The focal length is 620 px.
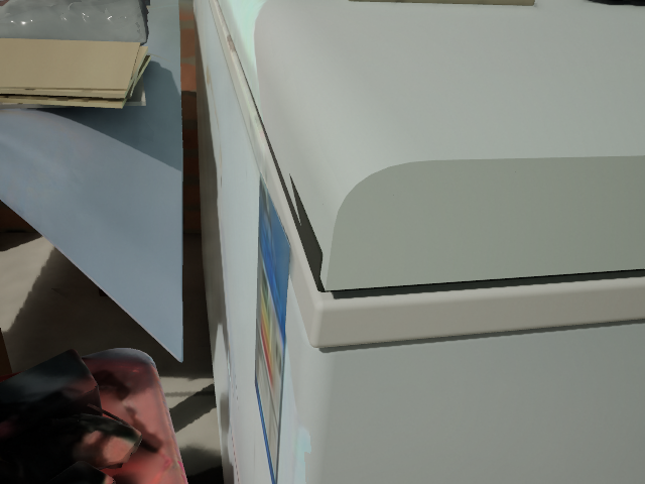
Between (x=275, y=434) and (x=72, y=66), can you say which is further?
(x=72, y=66)

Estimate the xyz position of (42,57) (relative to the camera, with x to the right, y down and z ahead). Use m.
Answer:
(-0.301, -0.198, 0.667)

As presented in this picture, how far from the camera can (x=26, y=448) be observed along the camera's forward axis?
51.2cm

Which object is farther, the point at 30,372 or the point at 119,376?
the point at 119,376

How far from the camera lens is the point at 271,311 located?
324 mm

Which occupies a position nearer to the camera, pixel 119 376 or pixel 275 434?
pixel 275 434

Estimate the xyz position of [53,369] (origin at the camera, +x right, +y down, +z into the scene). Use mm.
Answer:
(-250, 119, 578)

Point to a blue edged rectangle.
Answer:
[271, 268]

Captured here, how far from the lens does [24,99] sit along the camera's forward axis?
23.43 inches

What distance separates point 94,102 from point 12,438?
1.028 ft

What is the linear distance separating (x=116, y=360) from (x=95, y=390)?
9.6cm

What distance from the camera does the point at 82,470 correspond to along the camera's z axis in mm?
500

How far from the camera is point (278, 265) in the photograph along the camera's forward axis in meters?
0.292

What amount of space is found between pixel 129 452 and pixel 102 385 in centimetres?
11.9

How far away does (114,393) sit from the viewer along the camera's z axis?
0.619m

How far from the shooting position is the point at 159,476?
1.777 ft

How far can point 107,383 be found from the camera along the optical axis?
0.631 metres

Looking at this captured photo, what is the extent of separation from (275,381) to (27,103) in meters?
0.430
